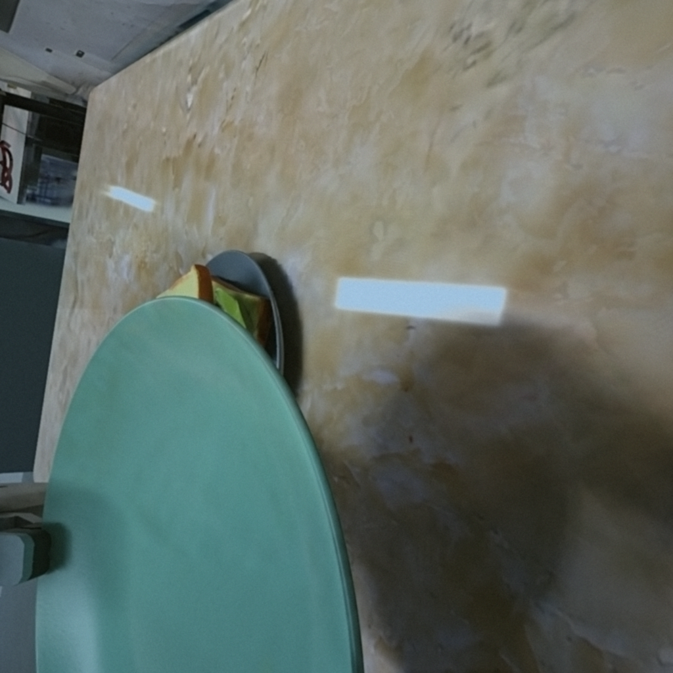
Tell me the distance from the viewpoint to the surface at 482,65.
10.7 inches.

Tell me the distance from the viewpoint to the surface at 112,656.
7.9 inches.

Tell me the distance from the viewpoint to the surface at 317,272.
14.4 inches.

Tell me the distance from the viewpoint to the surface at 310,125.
15.3 inches.

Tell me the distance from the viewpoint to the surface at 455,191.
10.9 inches.

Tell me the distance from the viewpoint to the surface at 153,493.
7.6 inches.

